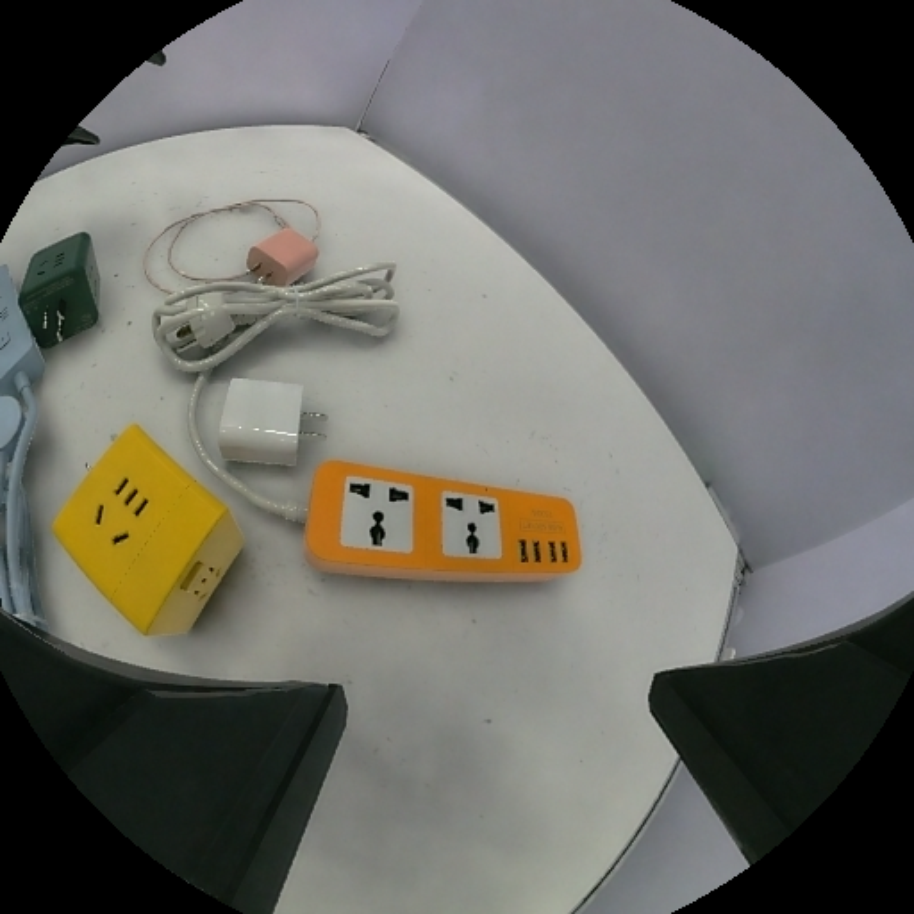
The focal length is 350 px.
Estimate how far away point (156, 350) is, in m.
0.162
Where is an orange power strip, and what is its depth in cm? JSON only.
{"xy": [536, 541], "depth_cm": 19.5}
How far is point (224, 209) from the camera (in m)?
0.236
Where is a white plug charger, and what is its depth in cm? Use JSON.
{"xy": [263, 423], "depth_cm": 15.4}
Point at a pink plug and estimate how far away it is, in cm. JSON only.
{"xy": [277, 249], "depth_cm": 20.6}
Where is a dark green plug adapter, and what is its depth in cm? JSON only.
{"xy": [90, 318], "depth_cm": 13.0}
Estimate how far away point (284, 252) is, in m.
0.209
